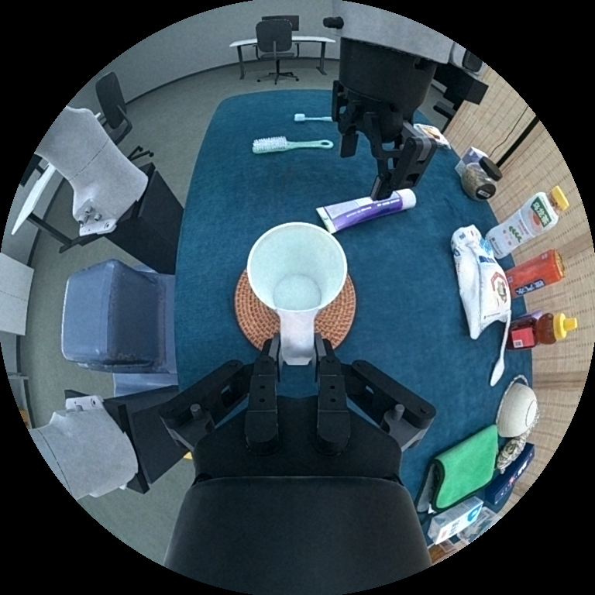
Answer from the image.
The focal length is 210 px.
**From the tips of the fingers, how far forward along the approach axis is the beige bowl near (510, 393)? Answer in a sentence.**
That'd be 1.0 centimeters.

**Would the red drink can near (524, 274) remain out ahead of the end effector after it moves 5 centimeters forward? Write 1 for yes and 0 for no.**
1

**gripper to the purple toothpaste tube near (349, 214): go left or go right? Tell me briefly.**
Right, no doubt.

**Are the jaws nearer the white drink bottle near (520, 223) or the white food bag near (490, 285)? Answer in a sentence.**
That's the white food bag.

**up or down, end-effector frame, gripper line to the red drink can, how far
Tell me briefly.**
Just 6.2 centimeters up.

**Lining up with the beige bowl — what's the left/right and up/down move for the gripper? Tell me briefly.**
Approximately 40.9 centimeters right and 15.6 centimeters down.

**How far to the side of the end effector does the red drink can lie? Tell me briefly.**
41.3 centimeters right or so.

**What distance along the pointing axis separates the jaws from the purple toothpaste tube near (349, 214)? Tell me briefly.**
Estimated 15.8 centimeters.

